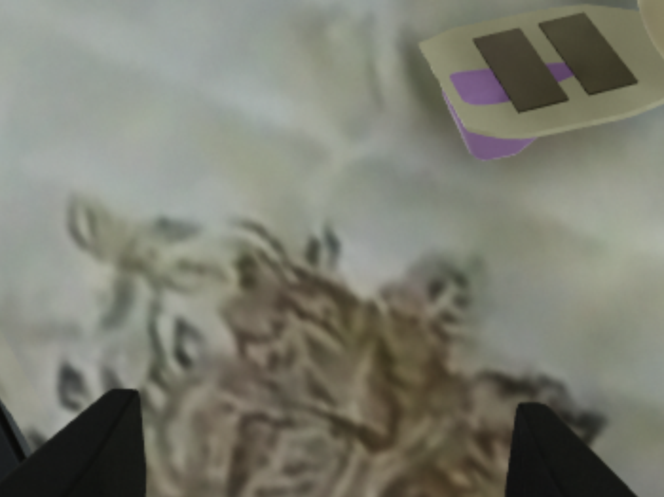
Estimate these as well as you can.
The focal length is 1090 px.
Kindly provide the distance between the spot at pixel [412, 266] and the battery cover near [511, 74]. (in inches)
1.8 inches
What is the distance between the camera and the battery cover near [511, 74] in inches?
8.1 inches
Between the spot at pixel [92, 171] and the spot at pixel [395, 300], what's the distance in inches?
2.7 inches
